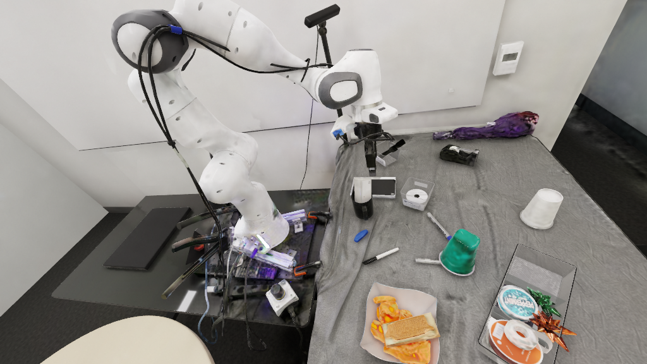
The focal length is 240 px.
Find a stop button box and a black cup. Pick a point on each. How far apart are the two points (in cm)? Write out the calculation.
Stop button box: pixel (287, 301), depth ≈ 72.0 cm
Black cup: pixel (366, 212), depth ≈ 88.3 cm
Gap across the image ≈ 36.8 cm
Depth gap = 88.3 - 72.0 = 16.3 cm
Straight-line distance = √(gap across the image² + depth gap²) = √(36.8² + 16.3²) = 40.2 cm
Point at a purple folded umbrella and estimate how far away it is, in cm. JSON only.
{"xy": [526, 121], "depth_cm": 107.5}
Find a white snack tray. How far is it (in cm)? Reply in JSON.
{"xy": [423, 304], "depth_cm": 66.3}
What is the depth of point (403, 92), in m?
1.195
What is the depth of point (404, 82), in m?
1.160
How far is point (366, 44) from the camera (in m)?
1.079
